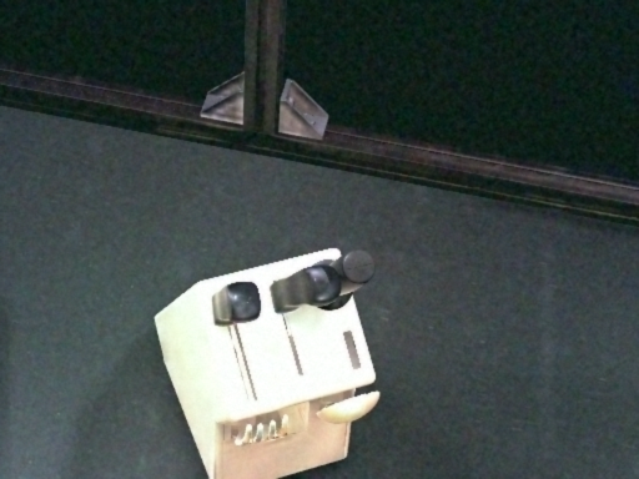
- Could you check if pixel (336, 349) is closer to the camera than 200cm? (yes/no)
- Yes.
- Estimate the real-world distance between the spoon located at (360, 407) and the fork located at (255, 432). Round it. Tell me briefly.
- About 5cm apart.
- What's the range from the camera to the fork located at (255, 432)? Round it. Tell me briefly.
- 69cm from the camera.
- Distance from camera: which is greater, the black handled knife located at (226, 301) or pixel (422, 215)? Tell me briefly.
- My answer is pixel (422, 215).
- Where along the depth axis is the spoon located at (360, 407), counting from the camera? Round it. Tell me briefly.
- About 67cm.
- I'm trying to figure out if pixel (5, 102) or pixel (548, 447) is closer to the camera. Which? Tell me briefly.
- Pixel (548, 447) is closer to the camera.
- Guess how far pixel (110, 475) is from the lens. Round it. Tell me briefly.
- Roughly 75cm from the viewpoint.
